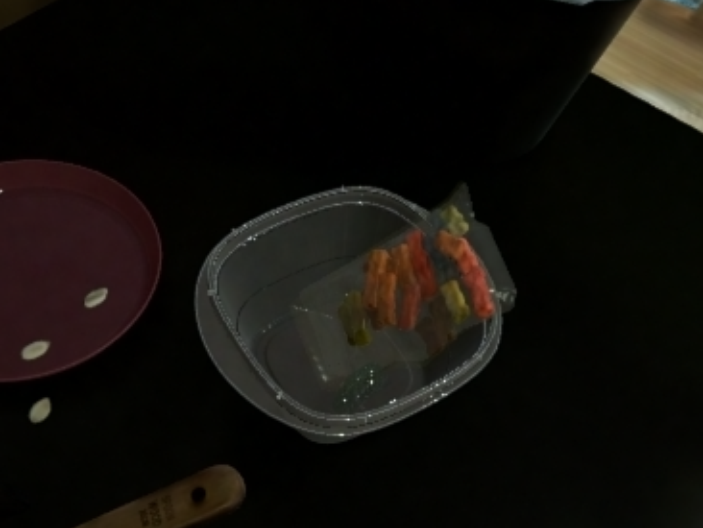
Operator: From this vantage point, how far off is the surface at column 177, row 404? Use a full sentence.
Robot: Measured from the camera, the surface at column 177, row 404 is 49 cm away.
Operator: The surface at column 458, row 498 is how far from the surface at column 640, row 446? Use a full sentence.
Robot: The vector from the surface at column 640, row 446 to the surface at column 458, row 498 has a length of 14 cm.
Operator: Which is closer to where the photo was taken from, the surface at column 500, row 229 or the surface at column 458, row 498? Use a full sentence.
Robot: The nearer to the camera, of the surface at column 500, row 229 and the surface at column 458, row 498, is the surface at column 458, row 498.
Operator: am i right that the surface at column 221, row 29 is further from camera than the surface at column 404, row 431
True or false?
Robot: true
